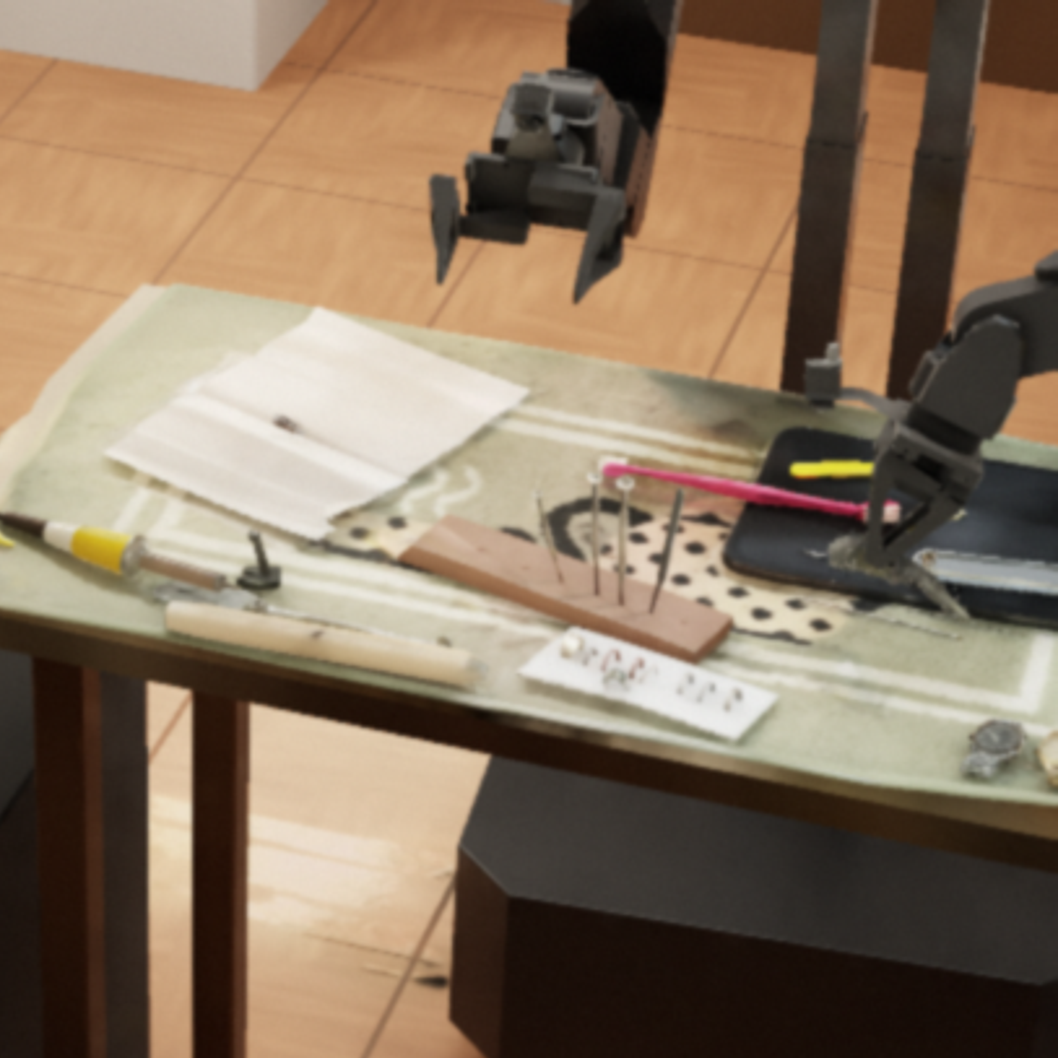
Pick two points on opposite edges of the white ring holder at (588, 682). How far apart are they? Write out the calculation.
Actual size ~ 16.4 cm
Edge pixels: (543, 649), (761, 715)
Size in pixels = sqrt((761 - 543)**2 + (715 - 649)**2) = 228 px
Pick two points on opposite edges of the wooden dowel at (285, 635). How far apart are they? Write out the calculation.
Actual size ~ 23.3 cm
Edge pixels: (166, 614), (488, 672)
Size in pixels = sqrt((488 - 166)**2 + (672 - 614)**2) = 327 px
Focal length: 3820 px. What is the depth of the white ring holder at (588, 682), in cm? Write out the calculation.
Depth = focal length * actual size / size in pixels = 3820 * 16.4 / 228 = 274.8 cm
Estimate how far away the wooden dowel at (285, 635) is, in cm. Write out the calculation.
Depth = focal length * actual size / size in pixels = 3820 * 23.3 / 327 = 272.2 cm
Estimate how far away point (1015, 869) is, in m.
3.52
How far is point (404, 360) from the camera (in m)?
3.02
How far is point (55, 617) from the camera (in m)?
2.72
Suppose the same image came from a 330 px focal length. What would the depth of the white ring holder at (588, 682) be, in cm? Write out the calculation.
Depth = focal length * actual size / size in pixels = 330 * 16.4 / 228 = 23.7 cm
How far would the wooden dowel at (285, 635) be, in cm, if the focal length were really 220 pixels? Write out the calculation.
Depth = focal length * actual size / size in pixels = 220 * 23.3 / 327 = 15.7 cm
